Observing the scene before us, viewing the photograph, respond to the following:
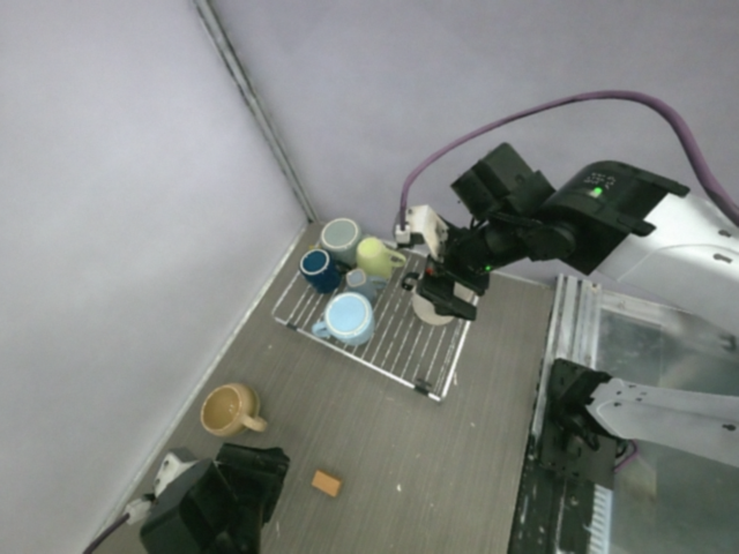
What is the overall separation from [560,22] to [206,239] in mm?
687

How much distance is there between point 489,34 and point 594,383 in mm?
504

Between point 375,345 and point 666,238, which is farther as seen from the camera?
point 375,345

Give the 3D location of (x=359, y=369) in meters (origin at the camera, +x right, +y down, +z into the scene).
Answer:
(-0.023, 0.216, 0.619)

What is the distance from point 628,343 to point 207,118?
38.04 inches

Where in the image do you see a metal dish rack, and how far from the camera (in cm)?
(423, 386), 50.5 cm

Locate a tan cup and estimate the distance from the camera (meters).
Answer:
[234, 412], 0.610 meters

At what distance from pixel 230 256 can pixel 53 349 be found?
33.3cm

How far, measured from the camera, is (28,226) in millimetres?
356

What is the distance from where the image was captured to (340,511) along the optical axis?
501 mm

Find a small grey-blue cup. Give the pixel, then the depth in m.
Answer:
(353, 284), 0.576 m

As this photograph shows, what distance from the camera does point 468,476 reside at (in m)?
0.496

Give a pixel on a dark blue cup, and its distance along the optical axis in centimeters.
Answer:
(321, 262), 62.1 centimeters

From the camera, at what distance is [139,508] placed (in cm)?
30.2

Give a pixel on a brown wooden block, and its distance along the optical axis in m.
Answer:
(334,483), 0.503 m

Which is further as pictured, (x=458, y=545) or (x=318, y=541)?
(x=318, y=541)

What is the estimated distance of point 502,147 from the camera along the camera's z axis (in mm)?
261

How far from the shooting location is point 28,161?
340 mm

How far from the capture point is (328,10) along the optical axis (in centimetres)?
40.2

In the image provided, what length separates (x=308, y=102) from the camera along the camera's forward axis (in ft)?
1.805

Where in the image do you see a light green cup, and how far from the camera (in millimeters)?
[367, 255], 588 millimeters

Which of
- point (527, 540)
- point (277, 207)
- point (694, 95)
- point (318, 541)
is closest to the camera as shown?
point (694, 95)

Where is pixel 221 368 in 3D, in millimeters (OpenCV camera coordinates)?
(-376, 232, 674)
